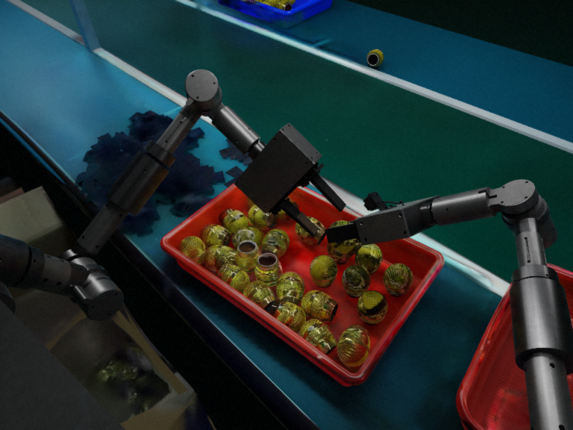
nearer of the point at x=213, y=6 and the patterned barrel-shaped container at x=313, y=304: the patterned barrel-shaped container at x=313, y=304
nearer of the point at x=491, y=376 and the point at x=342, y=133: the point at x=491, y=376
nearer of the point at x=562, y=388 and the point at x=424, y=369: the point at x=562, y=388
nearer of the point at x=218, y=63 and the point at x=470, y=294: the point at x=470, y=294
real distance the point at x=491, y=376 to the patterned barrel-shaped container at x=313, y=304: 31.5 cm
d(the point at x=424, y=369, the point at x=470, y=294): 19.0 cm
